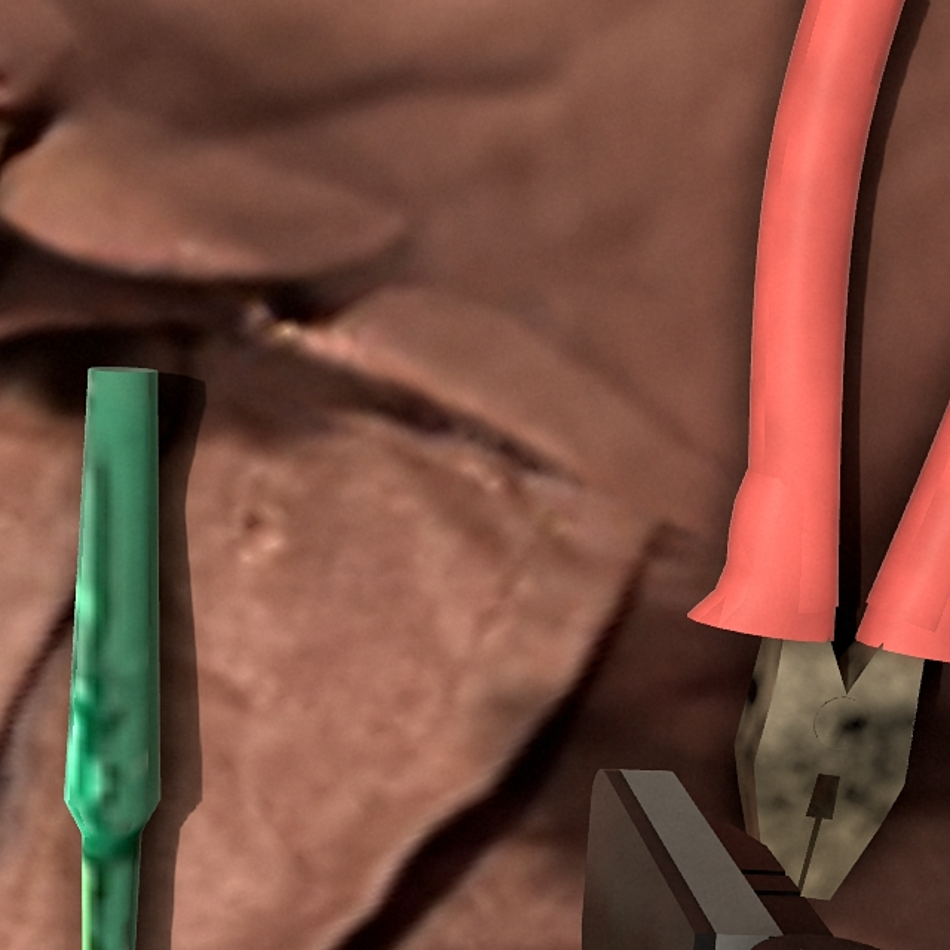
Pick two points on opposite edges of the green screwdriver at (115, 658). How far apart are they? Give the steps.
Real size ≈ 1.4 cm
Endpoints: (73, 658), (158, 658)
Size in pixels = 158 − 73 = 85 px
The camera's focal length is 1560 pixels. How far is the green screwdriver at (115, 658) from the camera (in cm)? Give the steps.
Depth = focal length × real size ÷ size in pixels = 1560 × 1.4 ÷ 85 = 25.7 cm
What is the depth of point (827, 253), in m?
0.241
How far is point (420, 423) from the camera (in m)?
0.259
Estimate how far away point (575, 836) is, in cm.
27.3
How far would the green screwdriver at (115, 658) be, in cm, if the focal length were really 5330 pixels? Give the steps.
Depth = focal length × real size ÷ size in pixels = 5330 × 1.4 ÷ 85 = 87.8 cm
